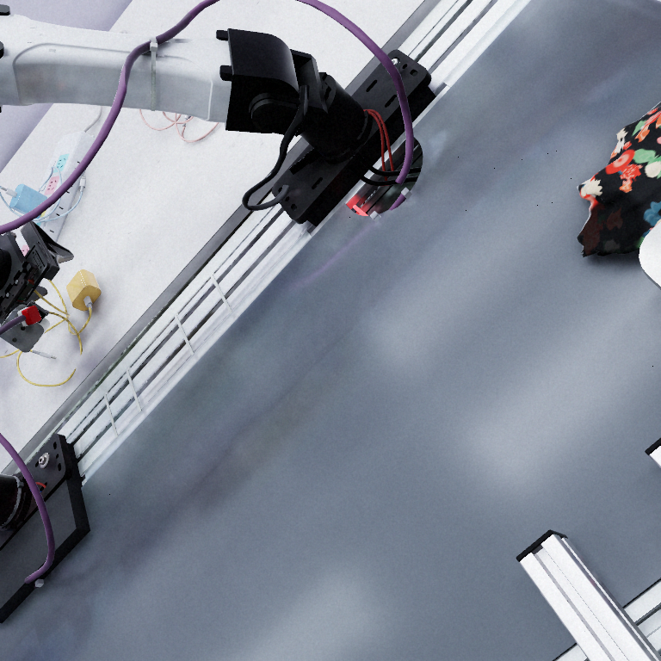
So how far is the yellow plug at (80, 297) from the spot at (354, 456)?
[1] 53.1 cm
[2] 25.7 cm
1
Of the yellow plug at (80, 297) and the spot at (354, 456), is the latter farther from the camera?
[1] Yes
[2] No
2
The spot at (348, 514) is how far from the camera?
[1] 85.9 cm
[2] 134.4 cm
[3] 54.9 cm
3
How far apart, point to point, are the spot at (421, 519) and the spot at (644, 61)?
[1] 40.8 cm
[2] 18.7 cm
1
whats closer to the camera the spot at (94, 7) or the spot at (180, 569)
[1] the spot at (180, 569)
[2] the spot at (94, 7)
1
How far back from the lens is the spot at (421, 519)?
[1] 140.1 cm
[2] 84.3 cm
[3] 50.7 cm
3
